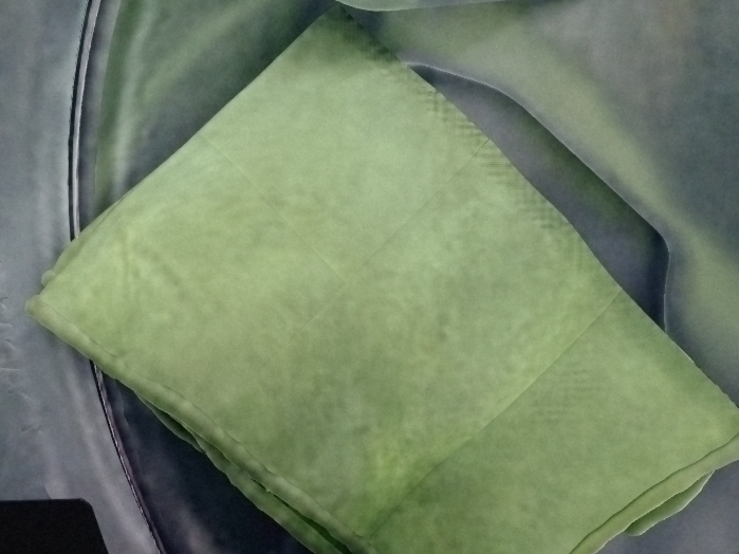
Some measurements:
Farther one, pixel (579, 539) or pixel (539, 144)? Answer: pixel (539, 144)
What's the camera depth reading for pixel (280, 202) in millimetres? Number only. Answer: 129
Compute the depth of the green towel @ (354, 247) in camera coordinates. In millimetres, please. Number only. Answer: 132
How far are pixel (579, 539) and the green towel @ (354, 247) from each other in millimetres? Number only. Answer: 61
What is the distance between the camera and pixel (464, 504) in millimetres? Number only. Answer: 139
